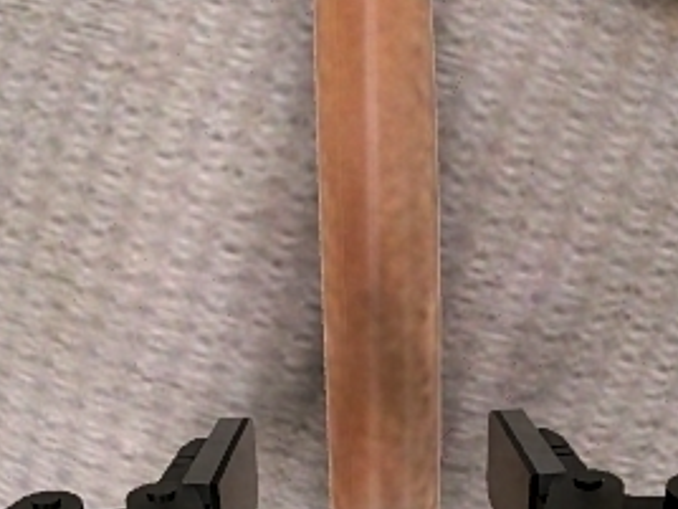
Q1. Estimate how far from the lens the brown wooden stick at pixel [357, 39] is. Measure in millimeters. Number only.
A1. 135

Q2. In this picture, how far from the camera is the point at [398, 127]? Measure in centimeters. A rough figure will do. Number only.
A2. 14

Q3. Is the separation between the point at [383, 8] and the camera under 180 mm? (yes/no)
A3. yes

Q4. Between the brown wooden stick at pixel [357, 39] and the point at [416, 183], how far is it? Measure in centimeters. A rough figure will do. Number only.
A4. 3

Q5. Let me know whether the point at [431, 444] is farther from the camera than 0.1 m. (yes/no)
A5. yes

